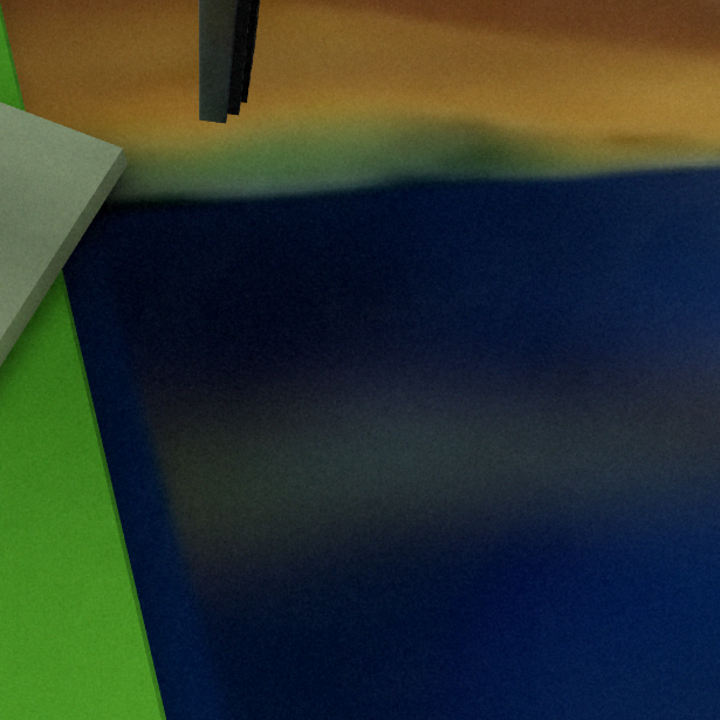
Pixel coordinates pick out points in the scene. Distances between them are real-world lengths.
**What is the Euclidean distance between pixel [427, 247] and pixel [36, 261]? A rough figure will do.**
~3 inches

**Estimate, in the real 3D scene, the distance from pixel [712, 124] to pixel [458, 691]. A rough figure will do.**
~7 inches

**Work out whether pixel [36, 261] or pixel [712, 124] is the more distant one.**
pixel [712, 124]

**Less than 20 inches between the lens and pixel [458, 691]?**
yes

